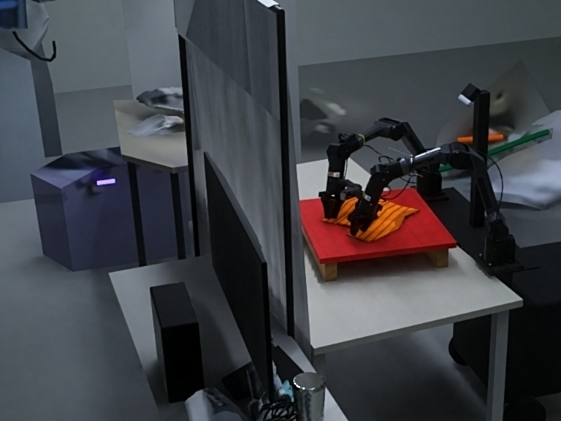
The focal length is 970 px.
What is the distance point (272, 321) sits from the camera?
2.963 meters

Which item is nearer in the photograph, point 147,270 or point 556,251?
point 147,270

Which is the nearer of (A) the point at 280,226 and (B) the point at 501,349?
(A) the point at 280,226

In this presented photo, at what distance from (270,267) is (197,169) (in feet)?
2.922

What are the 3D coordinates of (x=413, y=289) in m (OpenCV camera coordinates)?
(0.429, 0.252, 3.119)

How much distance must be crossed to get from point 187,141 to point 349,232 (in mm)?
856

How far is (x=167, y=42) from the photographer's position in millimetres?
4944

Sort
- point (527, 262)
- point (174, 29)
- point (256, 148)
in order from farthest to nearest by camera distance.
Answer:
1. point (174, 29)
2. point (527, 262)
3. point (256, 148)

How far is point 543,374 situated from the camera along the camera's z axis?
11.683 ft

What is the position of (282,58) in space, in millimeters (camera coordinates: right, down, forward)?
(5, -398, 2537)

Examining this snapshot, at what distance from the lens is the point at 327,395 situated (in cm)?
259.9

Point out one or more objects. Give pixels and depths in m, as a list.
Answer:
- board (417, 238): 3.227 m

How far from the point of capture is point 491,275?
3.157m

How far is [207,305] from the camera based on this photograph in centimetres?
307.0

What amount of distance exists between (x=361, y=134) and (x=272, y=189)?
1.968ft

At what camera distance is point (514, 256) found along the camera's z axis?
318.4cm

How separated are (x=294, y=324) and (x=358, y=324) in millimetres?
193

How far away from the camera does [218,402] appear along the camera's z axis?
2479 mm
